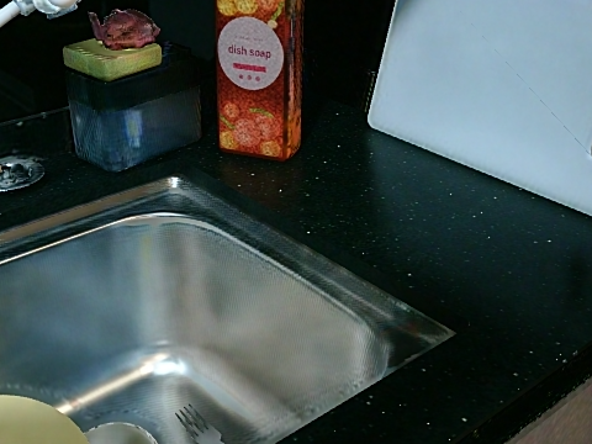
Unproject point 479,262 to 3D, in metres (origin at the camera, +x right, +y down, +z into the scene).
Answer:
(0.169, 0.037, 0.761)

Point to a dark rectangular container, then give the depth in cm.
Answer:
[165,123], 94.1 cm

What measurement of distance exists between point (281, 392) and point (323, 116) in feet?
1.272

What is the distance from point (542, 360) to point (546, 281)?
11.8 centimetres

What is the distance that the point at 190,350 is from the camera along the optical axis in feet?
3.164

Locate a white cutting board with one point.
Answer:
(496, 73)

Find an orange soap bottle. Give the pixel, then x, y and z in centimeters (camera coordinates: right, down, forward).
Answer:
(267, 31), at (-3.1, -20.2, 87.3)

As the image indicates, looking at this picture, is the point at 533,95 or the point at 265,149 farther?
the point at 265,149

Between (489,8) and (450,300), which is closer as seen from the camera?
(450,300)

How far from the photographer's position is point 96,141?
0.903 meters

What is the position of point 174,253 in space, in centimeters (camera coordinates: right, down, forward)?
(-13.7, 3.5, 92.4)

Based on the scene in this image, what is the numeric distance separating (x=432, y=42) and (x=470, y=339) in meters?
0.434

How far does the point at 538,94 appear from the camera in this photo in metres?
0.872

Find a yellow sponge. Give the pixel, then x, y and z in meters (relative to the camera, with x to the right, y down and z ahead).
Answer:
(111, 67), at (-0.188, -0.158, 0.839)

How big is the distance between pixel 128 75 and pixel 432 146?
360 mm

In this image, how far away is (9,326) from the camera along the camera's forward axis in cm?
83.7

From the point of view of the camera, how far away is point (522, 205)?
86.3cm

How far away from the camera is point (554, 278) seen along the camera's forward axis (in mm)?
739

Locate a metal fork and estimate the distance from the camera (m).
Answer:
[215,438], 0.869 m

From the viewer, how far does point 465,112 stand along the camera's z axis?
3.081 ft

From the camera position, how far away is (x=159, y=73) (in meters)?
0.908

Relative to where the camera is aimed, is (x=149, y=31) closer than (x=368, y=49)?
Yes
